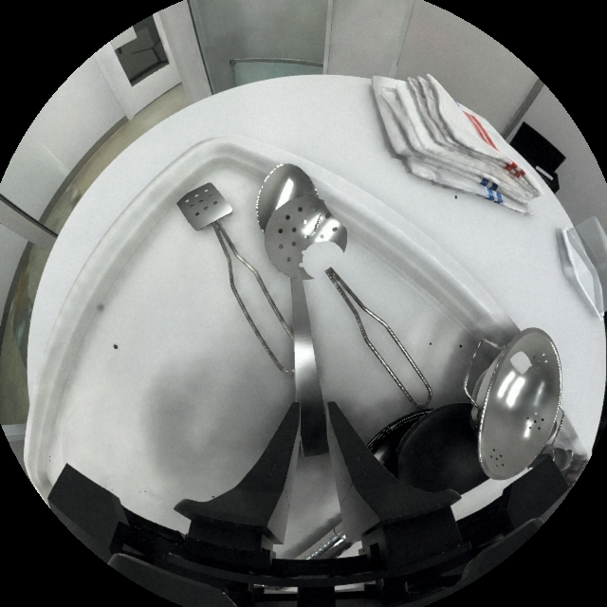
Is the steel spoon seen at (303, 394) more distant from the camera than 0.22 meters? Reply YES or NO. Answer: NO
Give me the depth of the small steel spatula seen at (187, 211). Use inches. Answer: The small steel spatula seen at (187, 211) sits about 5.4 inches away.
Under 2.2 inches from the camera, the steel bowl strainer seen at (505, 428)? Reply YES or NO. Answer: NO
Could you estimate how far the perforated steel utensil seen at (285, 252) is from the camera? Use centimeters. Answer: About 12.9 centimeters.
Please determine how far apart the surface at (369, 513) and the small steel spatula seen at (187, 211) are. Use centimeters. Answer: About 19.0 centimeters apart.
